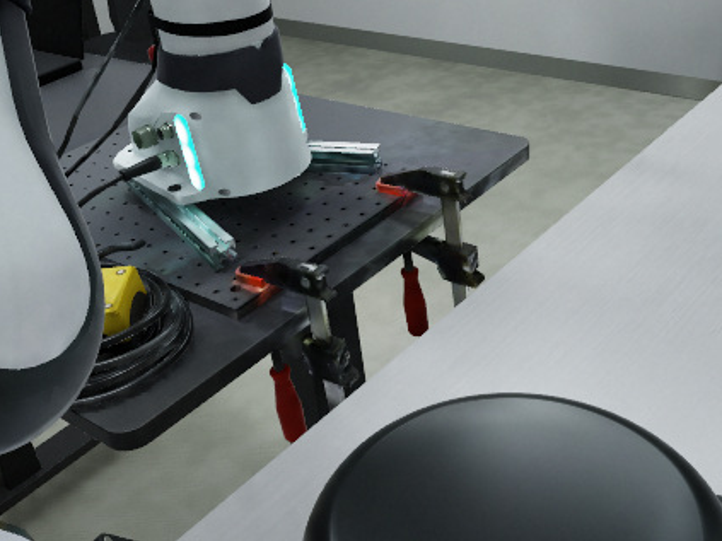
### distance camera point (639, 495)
Looks like 0.494 m.

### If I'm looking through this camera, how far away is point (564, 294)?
0.871 m, roughly.

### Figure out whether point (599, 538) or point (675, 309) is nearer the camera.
The nearer one is point (599, 538).

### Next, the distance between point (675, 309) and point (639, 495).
The distance is about 0.371 m.

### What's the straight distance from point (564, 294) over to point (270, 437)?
Looks like 1.383 m.

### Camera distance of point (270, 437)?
Approximately 2.146 m.

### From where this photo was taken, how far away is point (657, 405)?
Point (657, 405) sits about 0.724 m away.

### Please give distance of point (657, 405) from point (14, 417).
The distance is about 0.552 m.

